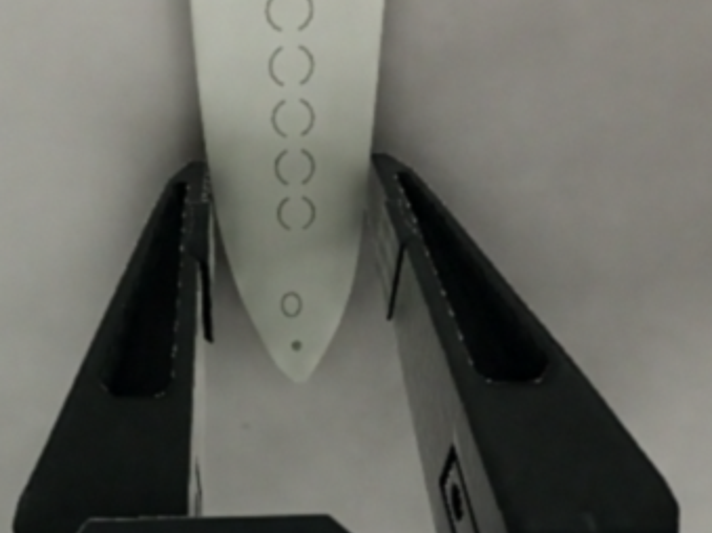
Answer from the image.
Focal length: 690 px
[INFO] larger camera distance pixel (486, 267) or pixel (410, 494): Pixel (410, 494)
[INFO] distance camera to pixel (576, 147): 12.8 cm
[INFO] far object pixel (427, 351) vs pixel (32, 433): Pixel (32, 433)
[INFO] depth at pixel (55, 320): 12.4 cm
